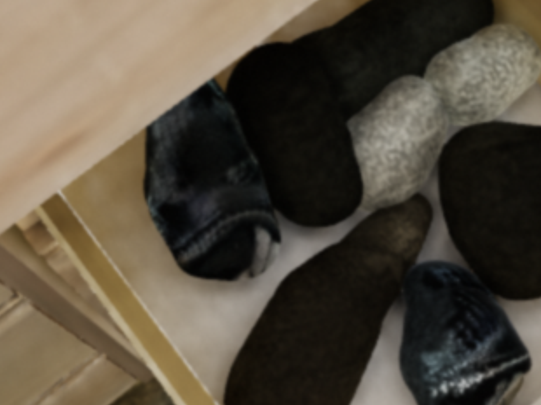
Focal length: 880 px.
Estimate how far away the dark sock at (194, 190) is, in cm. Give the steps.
True span ≈ 7.0 cm
Edge pixels: (148, 206), (259, 169)
Apparent span = √((259 - 148)² + (206 - 169)²) = 117 px
Depth = focal length × true span / apparent span = 880 × 7.0 / 117 = 52.6 cm
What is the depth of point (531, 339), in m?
0.562
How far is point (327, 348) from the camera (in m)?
0.502
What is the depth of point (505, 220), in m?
0.522
